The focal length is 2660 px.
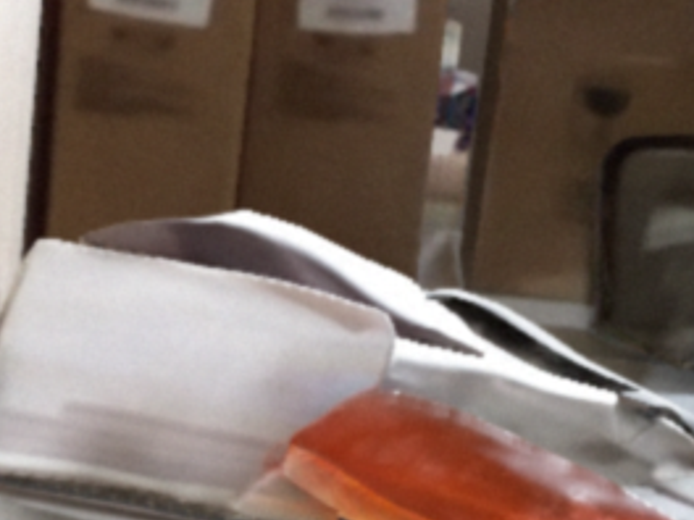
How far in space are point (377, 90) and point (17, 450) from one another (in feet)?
1.25

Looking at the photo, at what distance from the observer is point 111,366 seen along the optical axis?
123.2 cm

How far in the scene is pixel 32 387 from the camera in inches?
48.74

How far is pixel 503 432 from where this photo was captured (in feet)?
3.93

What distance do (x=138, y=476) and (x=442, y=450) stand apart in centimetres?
15.2

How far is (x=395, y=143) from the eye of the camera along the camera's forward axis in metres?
1.51

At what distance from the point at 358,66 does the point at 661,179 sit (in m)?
0.18

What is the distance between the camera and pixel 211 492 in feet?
3.90

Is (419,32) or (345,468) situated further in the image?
(419,32)

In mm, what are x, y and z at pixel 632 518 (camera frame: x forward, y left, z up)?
(1133, -120, -109)

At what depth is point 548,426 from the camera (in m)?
1.25

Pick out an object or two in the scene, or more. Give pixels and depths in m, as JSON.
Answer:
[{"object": "white packet", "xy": [124, 329], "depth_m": 1.237}]

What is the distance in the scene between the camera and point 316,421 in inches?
46.52

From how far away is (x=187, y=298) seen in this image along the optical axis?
1.24m

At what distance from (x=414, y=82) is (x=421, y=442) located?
1.329ft

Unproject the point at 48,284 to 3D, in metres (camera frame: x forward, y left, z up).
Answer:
(1.253, 0.141, -0.012)

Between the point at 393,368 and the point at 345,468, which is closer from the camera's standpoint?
the point at 345,468
